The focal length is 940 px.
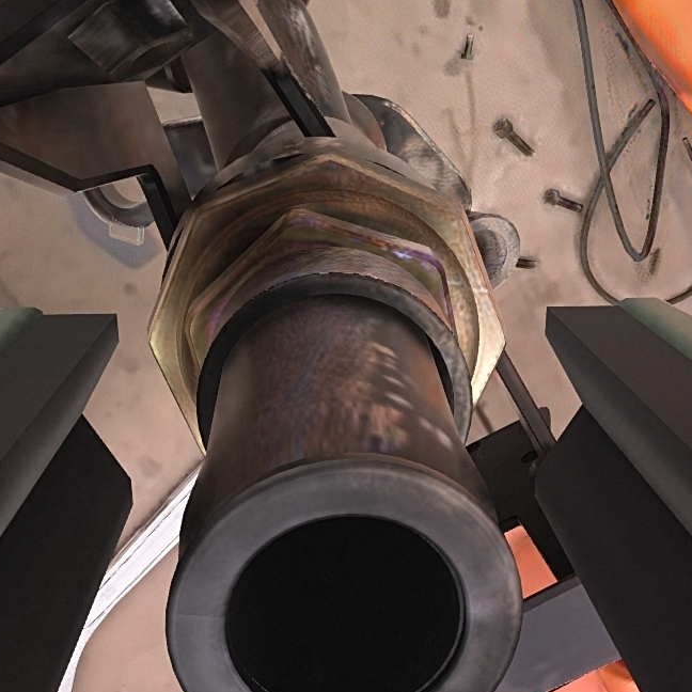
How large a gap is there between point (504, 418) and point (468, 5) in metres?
0.345

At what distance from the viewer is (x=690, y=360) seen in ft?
0.258

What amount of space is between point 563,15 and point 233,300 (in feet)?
2.153

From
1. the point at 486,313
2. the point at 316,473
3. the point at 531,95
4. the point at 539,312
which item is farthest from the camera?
the point at 539,312

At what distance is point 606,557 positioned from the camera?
0.080 meters

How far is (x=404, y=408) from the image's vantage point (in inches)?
2.64

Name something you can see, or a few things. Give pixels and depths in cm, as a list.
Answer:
- dark spacer ring (291,272): 9.9 cm

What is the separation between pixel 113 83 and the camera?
0.438 ft

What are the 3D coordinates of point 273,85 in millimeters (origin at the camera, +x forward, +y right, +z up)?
(140, -11, 38)

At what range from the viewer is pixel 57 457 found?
0.087 metres

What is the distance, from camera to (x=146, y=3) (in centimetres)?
7.2

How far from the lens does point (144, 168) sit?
0.136m

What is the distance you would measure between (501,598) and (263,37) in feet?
0.232

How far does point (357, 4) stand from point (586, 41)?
0.160m

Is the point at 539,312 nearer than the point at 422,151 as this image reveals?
No

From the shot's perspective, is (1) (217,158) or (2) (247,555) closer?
(2) (247,555)

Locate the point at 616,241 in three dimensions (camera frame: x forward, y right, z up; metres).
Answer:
(0.788, 0.224, 0.086)

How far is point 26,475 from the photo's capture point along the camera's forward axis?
2.53 inches
